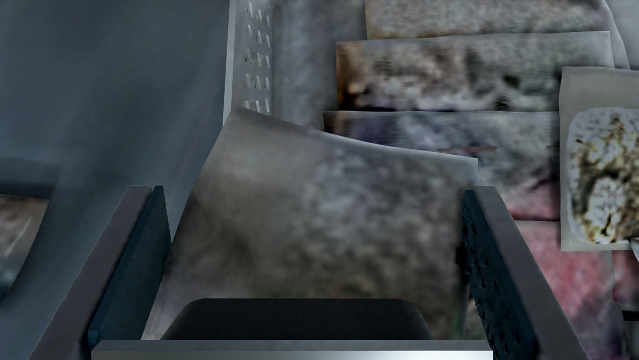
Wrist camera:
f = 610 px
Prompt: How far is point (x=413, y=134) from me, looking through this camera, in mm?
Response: The camera is 274 mm from point (x=413, y=134).

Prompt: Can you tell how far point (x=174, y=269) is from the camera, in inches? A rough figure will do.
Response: It's 6 in away.

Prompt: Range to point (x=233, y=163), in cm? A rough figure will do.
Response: Depth: 17 cm.

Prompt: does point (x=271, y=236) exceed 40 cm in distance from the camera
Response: no

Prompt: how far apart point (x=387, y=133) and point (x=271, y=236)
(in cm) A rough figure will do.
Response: Around 13 cm.

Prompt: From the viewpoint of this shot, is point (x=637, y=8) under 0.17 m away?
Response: no

